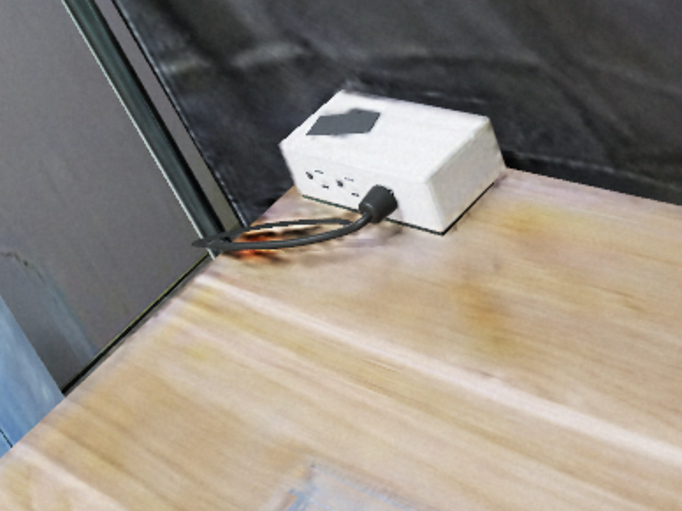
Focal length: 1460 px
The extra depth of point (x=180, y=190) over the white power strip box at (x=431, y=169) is 27.3 cm.
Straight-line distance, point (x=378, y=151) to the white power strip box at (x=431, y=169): 5.1 cm.
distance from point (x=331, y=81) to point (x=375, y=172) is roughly 14.5 cm
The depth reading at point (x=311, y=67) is 106.4 cm.
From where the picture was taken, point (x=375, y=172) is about 94.7 cm away.
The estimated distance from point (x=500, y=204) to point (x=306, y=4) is 19.4 cm.
